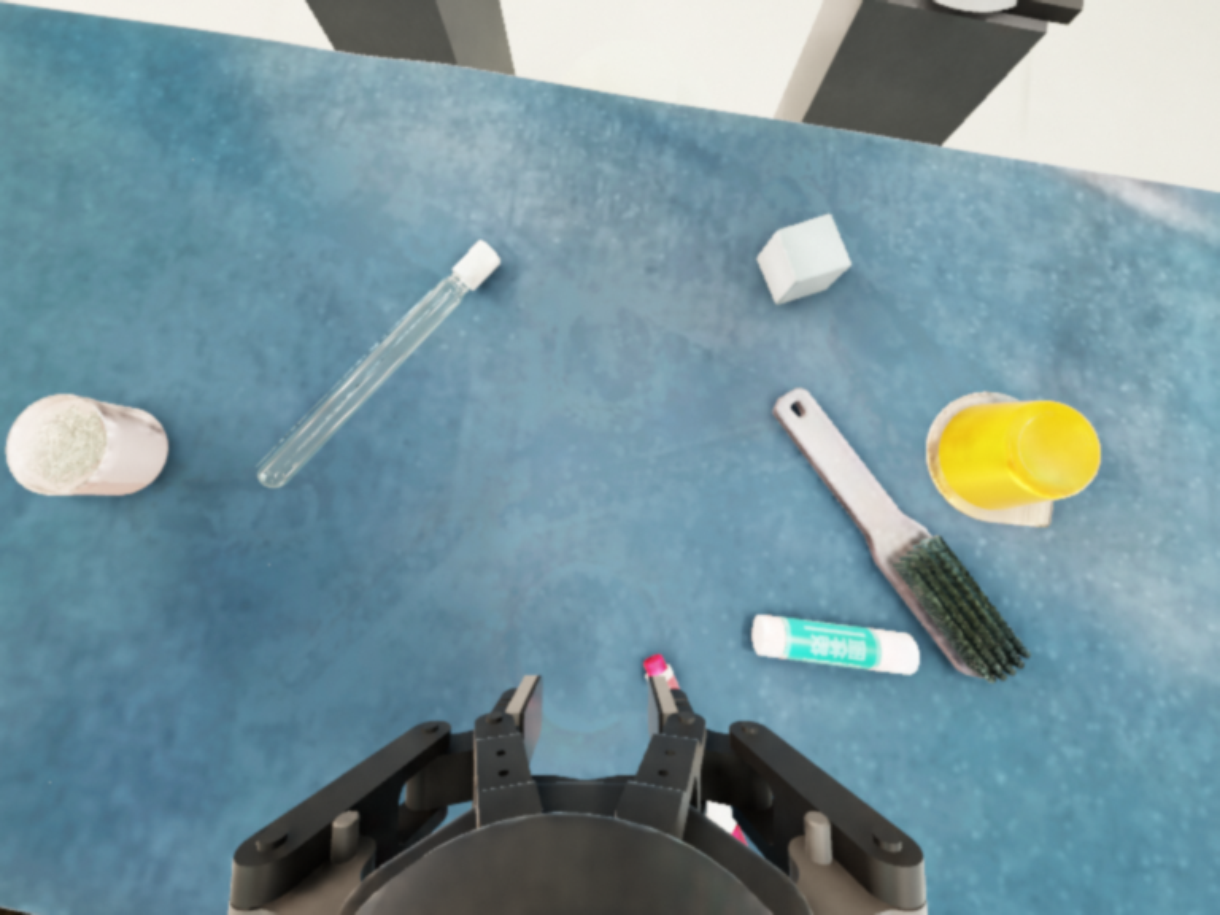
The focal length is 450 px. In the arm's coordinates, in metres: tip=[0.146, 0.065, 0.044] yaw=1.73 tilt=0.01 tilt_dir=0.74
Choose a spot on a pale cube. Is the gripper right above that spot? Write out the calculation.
Pale cube: at (812, 250)
Where the gripper would land: (599, 627)
Offset right in the image ≈ 0.134 m
Offset up in the image ≈ 0.239 m
Image right, in the arm's axes = (cos(yaw), sin(yaw)) = (cos(1.73), sin(1.73)) = (-0.159, 0.987)
Image up, in the arm's axes = (-sin(yaw), cos(yaw)) = (-0.987, -0.159)
Move = offset right * image right + offset up * image up = 0.134 * (-0.159, 0.987) + 0.239 * (-0.987, -0.159) = (-0.257, 0.094) m
New position = tip + move = (0.146, 0.065) + (-0.257, 0.094) = (-0.111, 0.159) m
Distance to move = sqrt((-0.257)^2 + 0.094^2) = 0.274 m
Lined up (within 0.02 m)? 0.274 >= 0.02, so no
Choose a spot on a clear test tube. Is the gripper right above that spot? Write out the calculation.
Clear test tube: at (370, 377)
Where the gripper would land: (599, 627)
Offset right in the image ≈ -0.148 m
Offset up in the image ≈ 0.162 m
Image right, in the arm's axes = (cos(yaw), sin(yaw)) = (cos(1.73), sin(1.73)) = (-0.159, 0.987)
Image up, in the arm's axes = (-sin(yaw), cos(yaw)) = (-0.987, -0.159)
Move = offset right * image right + offset up * image up = -0.148 * (-0.159, 0.987) + 0.162 * (-0.987, -0.159) = (-0.136, -0.172) m
New position = tip + move = (0.146, 0.065) + (-0.136, -0.172) = (0.010, -0.107) m
Distance to move = sqrt((-0.136)^2 + (-0.172)^2) = 0.219 m
Lined up (within 0.02 m)? 0.219 >= 0.02, so no
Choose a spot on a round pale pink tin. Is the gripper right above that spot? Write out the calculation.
Round pale pink tin: at (67, 428)
Where the gripper would land: (599, 627)
Offset right in the image ≈ -0.314 m
Offset up in the image ≈ 0.124 m
Image right, in the arm's axes = (cos(yaw), sin(yaw)) = (cos(1.73), sin(1.73)) = (-0.159, 0.987)
Image up, in the arm's axes = (-sin(yaw), cos(yaw)) = (-0.987, -0.159)
Move = offset right * image right + offset up * image up = -0.314 * (-0.159, 0.987) + 0.124 * (-0.987, -0.159) = (-0.072, -0.330) m
New position = tip + move = (0.146, 0.065) + (-0.072, -0.330) = (0.074, -0.265) m
Distance to move = sqrt((-0.072)^2 + (-0.330)^2) = 0.338 m
Lined up (within 0.02 m)? 0.338 >= 0.02, so no
